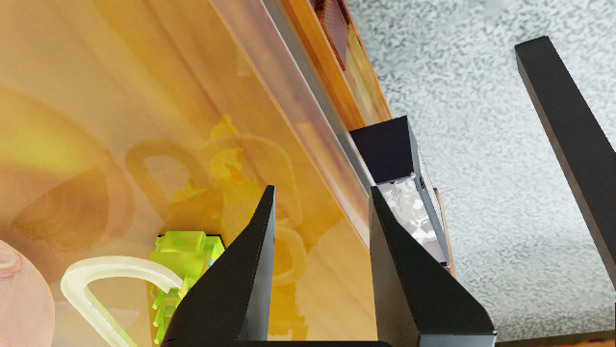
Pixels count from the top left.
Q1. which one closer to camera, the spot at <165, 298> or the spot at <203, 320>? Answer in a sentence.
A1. Out of the spot at <165, 298> and the spot at <203, 320>, closest to the camera is the spot at <203, 320>.

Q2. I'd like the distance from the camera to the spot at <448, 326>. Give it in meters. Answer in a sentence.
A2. From the lens, the spot at <448, 326> is about 0.117 m away.

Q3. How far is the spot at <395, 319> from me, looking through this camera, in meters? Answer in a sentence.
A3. The estimated depth of the spot at <395, 319> from the camera is 0.141 m.

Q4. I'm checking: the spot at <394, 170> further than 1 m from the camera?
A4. No

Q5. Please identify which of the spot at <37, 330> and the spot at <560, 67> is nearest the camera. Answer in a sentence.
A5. The spot at <37, 330> and the spot at <560, 67> differ in depth, and the closer of them is the spot at <37, 330>.

